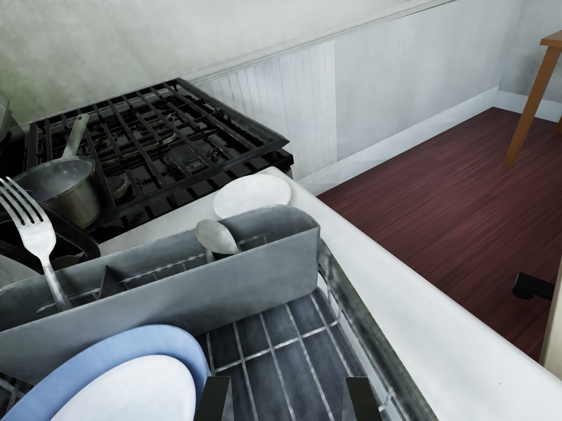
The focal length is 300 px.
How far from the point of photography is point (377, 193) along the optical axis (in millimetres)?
1962

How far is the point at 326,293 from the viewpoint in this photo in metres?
0.403

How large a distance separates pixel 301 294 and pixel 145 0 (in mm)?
1233

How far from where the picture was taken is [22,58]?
98.9 centimetres

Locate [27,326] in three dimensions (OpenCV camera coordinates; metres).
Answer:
(-0.198, 0.091, 0.238)

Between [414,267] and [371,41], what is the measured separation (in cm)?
123.1

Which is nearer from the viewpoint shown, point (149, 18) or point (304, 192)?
point (304, 192)

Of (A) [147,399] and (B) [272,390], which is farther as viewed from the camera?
(B) [272,390]

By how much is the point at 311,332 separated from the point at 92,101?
1.228 metres

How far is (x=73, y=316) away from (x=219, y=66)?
1269 mm

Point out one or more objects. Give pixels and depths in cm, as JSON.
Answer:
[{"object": "spoon", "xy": [225, 244], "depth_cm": 30.1}, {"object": "black stove grate", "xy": [243, 120], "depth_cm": 78.8}, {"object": "dish rack", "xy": [358, 317], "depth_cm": 27.5}, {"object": "metal fork", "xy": [36, 237], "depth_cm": 26.5}]

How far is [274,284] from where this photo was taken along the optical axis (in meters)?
0.309

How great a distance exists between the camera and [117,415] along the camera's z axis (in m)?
0.265

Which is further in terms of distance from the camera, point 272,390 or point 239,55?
point 239,55

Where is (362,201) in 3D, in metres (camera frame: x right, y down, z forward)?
(0.515, -0.057, 1.924)

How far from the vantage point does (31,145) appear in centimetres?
85.3

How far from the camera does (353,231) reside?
483 millimetres

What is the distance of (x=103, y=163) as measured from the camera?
0.806 meters
